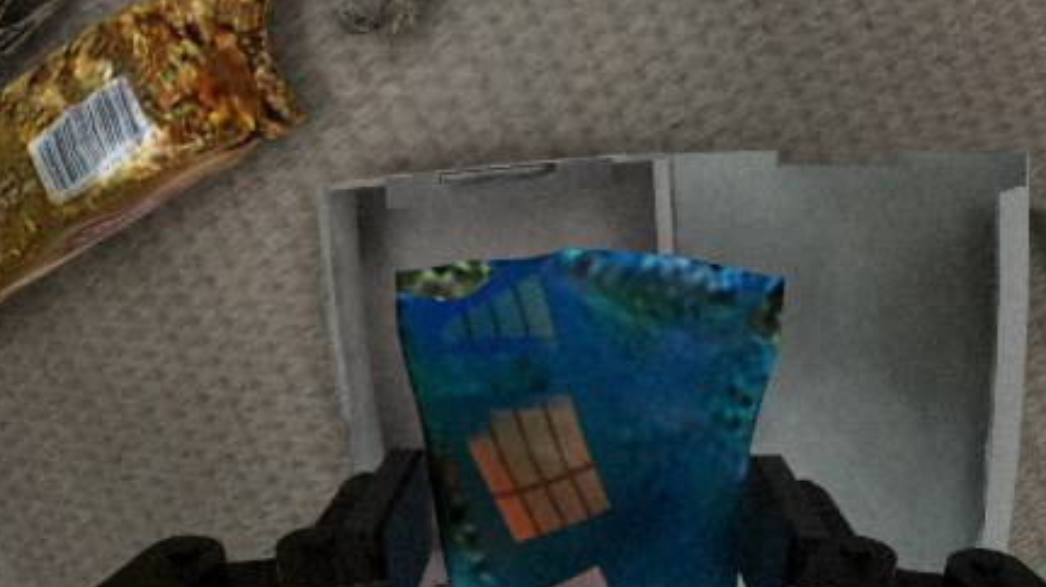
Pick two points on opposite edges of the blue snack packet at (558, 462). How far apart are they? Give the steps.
Physical size ≈ 5.4 cm
Opposite edges: (427, 456), (747, 471)
Size in pixels = sqrt((747 - 427)^2 + (471 - 456)^2) = 320 px
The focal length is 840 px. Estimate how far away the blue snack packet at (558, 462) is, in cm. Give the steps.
Distance = focal length * physical size / size in pixels = 840 * 5.4 / 320 = 14.2 cm
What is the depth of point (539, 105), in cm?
25.2
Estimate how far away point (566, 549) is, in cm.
13.9
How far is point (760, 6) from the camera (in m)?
0.247
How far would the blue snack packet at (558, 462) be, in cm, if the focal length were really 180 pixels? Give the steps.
Distance = focal length * physical size / size in pixels = 180 * 5.4 / 320 = 3.0 cm
